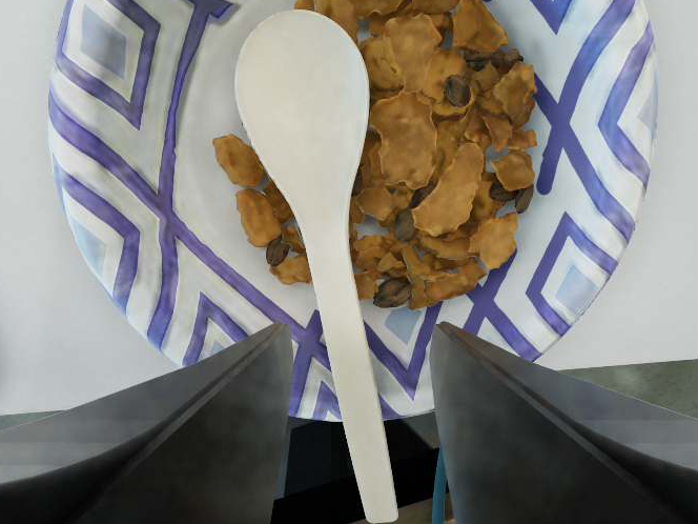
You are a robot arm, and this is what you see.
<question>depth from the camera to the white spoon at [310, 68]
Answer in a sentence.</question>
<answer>The depth of the white spoon at [310, 68] is 14.7 cm.</answer>
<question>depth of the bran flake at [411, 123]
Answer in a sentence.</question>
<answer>The depth of the bran flake at [411, 123] is 15.0 cm.</answer>
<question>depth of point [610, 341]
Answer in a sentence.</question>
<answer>The depth of point [610, 341] is 19.5 cm.</answer>
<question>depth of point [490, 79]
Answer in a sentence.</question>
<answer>The depth of point [490, 79] is 14.8 cm.</answer>
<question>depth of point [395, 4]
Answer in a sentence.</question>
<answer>The depth of point [395, 4] is 14.3 cm.</answer>
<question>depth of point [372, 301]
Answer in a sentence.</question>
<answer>The depth of point [372, 301] is 18.2 cm.</answer>
